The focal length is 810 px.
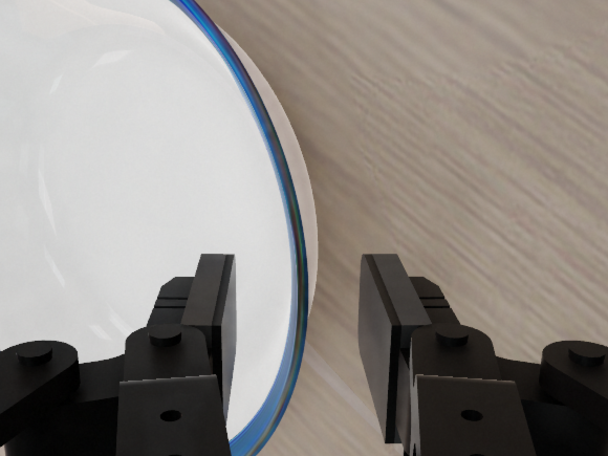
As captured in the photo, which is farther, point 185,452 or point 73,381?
point 73,381

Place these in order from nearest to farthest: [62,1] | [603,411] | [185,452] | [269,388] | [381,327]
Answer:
1. [185,452]
2. [603,411]
3. [381,327]
4. [269,388]
5. [62,1]

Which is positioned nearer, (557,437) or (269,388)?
(557,437)

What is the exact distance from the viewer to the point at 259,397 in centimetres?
18.9

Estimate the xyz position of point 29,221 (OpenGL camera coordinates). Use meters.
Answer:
(-0.087, 0.002, -0.252)

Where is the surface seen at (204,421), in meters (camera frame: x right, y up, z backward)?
(-0.011, -0.022, -0.090)

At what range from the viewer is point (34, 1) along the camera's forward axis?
0.678ft

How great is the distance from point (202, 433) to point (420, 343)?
4.4 centimetres

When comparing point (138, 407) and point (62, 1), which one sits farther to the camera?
point (62, 1)

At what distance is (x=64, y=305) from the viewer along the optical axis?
25.2cm

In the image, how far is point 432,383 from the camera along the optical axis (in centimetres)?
10.0

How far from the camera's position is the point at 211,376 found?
0.328 feet

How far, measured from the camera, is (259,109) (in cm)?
15.7

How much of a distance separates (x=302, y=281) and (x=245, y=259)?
0.053 metres

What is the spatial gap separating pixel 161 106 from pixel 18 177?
62mm

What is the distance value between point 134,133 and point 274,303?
64 millimetres

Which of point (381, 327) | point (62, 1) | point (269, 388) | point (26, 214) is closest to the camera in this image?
point (381, 327)

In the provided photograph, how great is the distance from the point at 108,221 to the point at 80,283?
0.083ft

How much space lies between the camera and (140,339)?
12.1 cm

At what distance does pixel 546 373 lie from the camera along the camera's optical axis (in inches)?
4.59

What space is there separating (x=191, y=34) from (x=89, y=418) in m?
0.106

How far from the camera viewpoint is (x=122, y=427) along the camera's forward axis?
0.290 feet

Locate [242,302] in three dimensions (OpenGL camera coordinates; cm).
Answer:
(-1.6, -2.0, -21.6)
